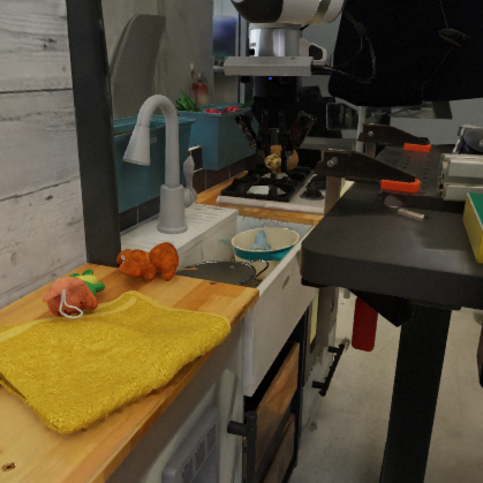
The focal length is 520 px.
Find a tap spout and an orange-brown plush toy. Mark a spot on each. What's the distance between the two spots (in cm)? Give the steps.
Tap spout: pixel (134, 152), depth ≈ 72.6 cm
Orange-brown plush toy: pixel (168, 254), depth ≈ 67.1 cm
Difference across the image ≈ 15.2 cm
Depth difference = 72.6 - 67.1 = 5.5 cm
Straight-line distance = √(difference across the image² + depth difference²) = √(15.2² + 5.5²) = 16.2 cm
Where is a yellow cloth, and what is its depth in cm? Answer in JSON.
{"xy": [51, 382], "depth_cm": 44.2}
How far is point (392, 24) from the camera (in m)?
1.623
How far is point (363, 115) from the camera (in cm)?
177.4
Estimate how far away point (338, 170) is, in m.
0.530
